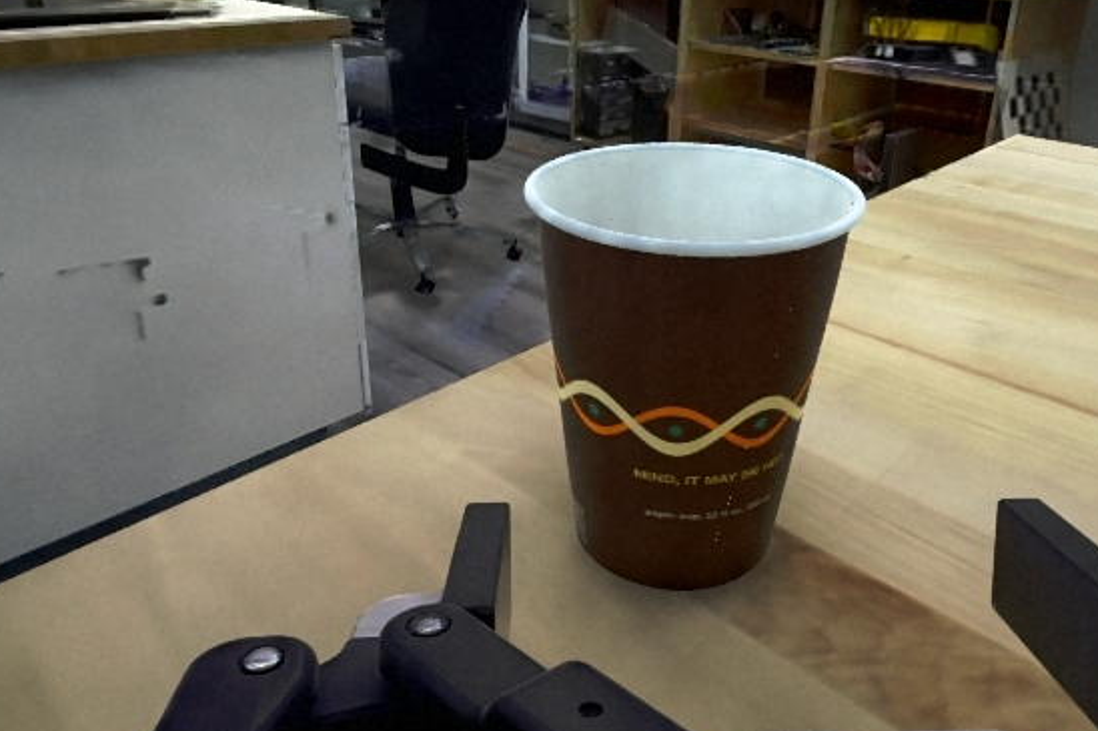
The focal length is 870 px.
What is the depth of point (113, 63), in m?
1.24
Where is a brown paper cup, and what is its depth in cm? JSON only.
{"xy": [692, 451], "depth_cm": 21.6}
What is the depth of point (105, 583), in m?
0.24
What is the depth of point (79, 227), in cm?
126.5
